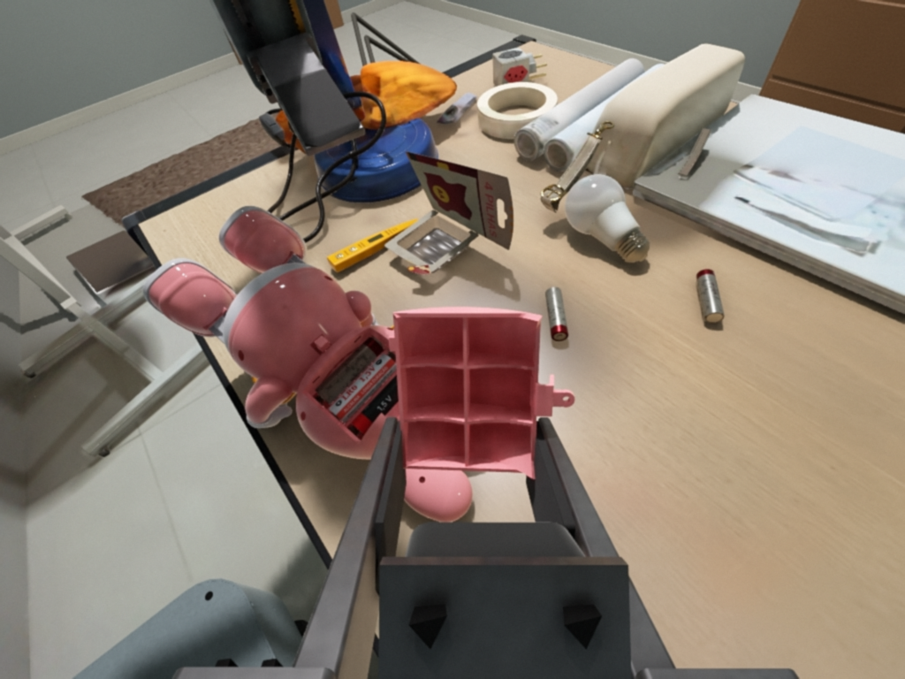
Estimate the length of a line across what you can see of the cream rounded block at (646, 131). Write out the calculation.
True size ≈ 10.9 cm
Opposite edges: (608, 103), (692, 166)
Size in the image = √((692 - 608)² + (166 - 103)²) = 105 px
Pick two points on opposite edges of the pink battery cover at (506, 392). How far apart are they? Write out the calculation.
True size ≈ 6.0 cm
Opposite edges: (397, 384), (574, 398)
Size in the image = √((574 - 397)² + (398 - 384)²) = 178 px
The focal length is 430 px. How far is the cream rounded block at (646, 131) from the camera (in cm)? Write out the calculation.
Distance from the camera = focal length · true size / size in the image = 430 · 10.9 / 105 = 44.6 cm
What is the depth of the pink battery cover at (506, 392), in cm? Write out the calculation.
Distance from the camera = focal length · true size / size in the image = 430 · 6.0 / 178 = 14.5 cm
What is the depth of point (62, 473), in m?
1.19
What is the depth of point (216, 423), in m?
1.23
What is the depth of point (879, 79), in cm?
128.0
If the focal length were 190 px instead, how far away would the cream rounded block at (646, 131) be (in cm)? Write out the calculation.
Distance from the camera = focal length · true size / size in the image = 190 · 10.9 / 105 = 19.7 cm
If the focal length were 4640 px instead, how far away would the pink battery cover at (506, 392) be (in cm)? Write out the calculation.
Distance from the camera = focal length · true size / size in the image = 4640 · 6.0 / 178 = 156.4 cm
